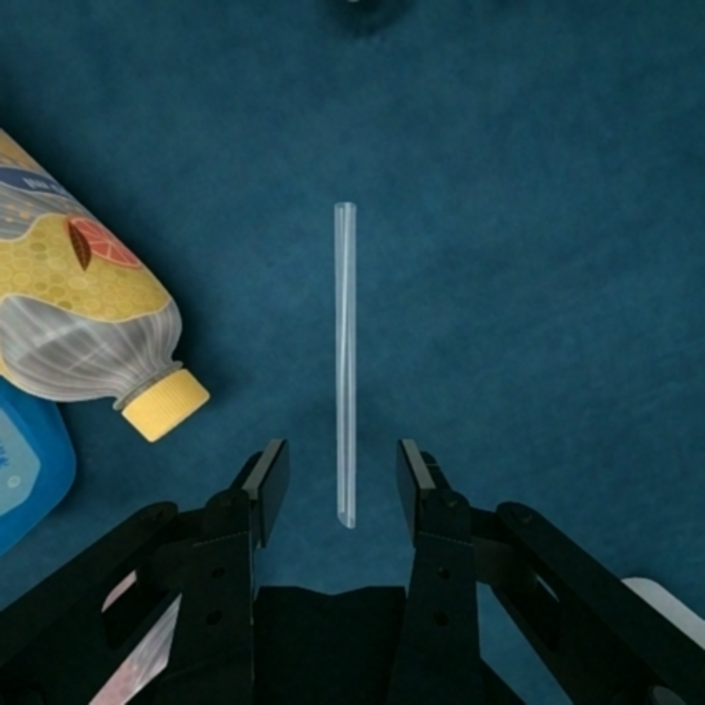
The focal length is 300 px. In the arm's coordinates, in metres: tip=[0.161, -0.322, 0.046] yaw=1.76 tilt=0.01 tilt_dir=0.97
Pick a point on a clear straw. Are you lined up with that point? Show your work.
Clear straw: pixel (347, 273)
Where the gripper would land: (344, 427)
Error right in the picture ≈ 0.002 m
Error up in the picture ≈ 0.084 m
Picture right, in the arm's axes = (cos(yaw), sin(yaw)) = (cos(1.76), sin(1.76)) = (-0.188, 0.982)
Picture up, in the arm's axes = (-sin(yaw), cos(yaw)) = (-0.982, -0.188)
Move = error right · picture right + error up · picture up = 0.002 · (-0.188, 0.982) + 0.084 · (-0.982, -0.188) = (-0.083, -0.014) m
Goal = tip + move = (0.161, -0.322) + (-0.083, -0.014) = (0.078, -0.336) m
Length of the move = √((-0.083)² + (-0.014)²) = 0.084 m
Lined up (within 0.02 m)? 0.084 ≥ 0.02, so no
